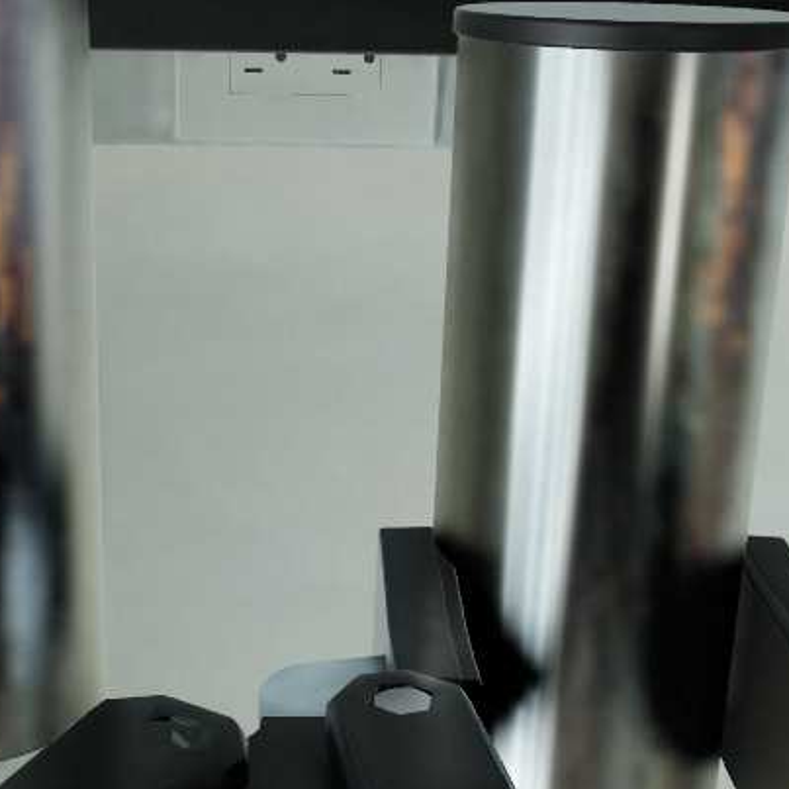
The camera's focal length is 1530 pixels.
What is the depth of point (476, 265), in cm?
14.3
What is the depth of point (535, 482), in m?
0.144
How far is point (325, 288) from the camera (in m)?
0.749
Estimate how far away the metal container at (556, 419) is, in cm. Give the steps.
Real size ≈ 3.1 cm
Opposite edges: (438, 415), (759, 428)
Apparent size = √((759 − 438)² + (428 − 415)²) = 321 px
Distance = focal length × real size / apparent size = 1530 × 3.1 / 321 = 14.8 cm
